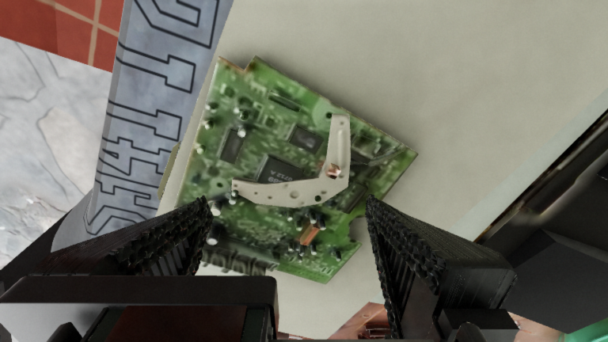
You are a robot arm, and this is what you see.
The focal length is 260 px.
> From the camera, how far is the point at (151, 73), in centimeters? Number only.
19.0
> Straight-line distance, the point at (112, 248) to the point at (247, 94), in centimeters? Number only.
9.4
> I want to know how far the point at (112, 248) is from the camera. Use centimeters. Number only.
8.1
